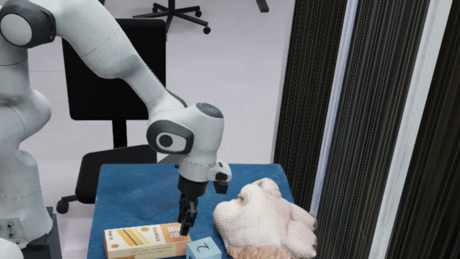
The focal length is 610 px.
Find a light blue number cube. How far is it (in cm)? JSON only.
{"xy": [199, 252], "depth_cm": 157.4}
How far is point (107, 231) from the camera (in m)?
1.659
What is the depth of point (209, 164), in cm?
146.1
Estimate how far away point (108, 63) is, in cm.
131.4
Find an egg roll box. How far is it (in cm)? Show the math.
Location: (160, 247)
Endpoints: (104, 247), (189, 237)
Span in the image = sqrt((189 - 104)^2 + (247 - 237)^2) = 86 px
Actual span ≈ 22.9 cm
Depth = focal length * actual span / span in the image = 610 * 22.9 / 86 = 162.4 cm
